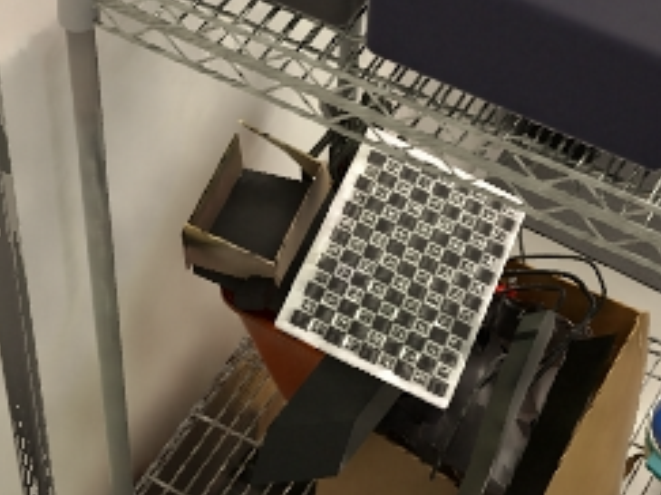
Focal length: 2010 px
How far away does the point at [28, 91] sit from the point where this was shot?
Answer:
Approx. 1.81 metres
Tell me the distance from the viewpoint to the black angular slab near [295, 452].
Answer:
Approx. 2.10 metres
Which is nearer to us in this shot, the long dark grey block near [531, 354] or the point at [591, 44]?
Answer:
The point at [591, 44]
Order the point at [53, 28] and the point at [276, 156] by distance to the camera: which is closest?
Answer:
The point at [53, 28]
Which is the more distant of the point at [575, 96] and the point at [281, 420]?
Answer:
The point at [281, 420]
